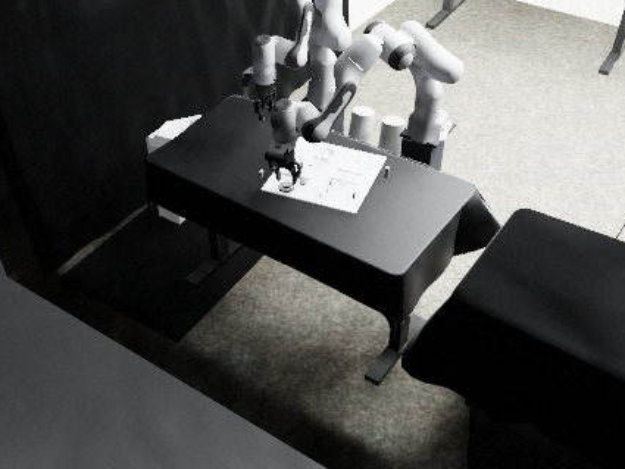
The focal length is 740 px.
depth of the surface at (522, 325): ~2.38 m.
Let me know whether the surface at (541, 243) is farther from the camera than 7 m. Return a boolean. False
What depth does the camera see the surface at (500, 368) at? ~2.45 m.
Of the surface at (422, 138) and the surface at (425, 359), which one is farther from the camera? The surface at (422, 138).
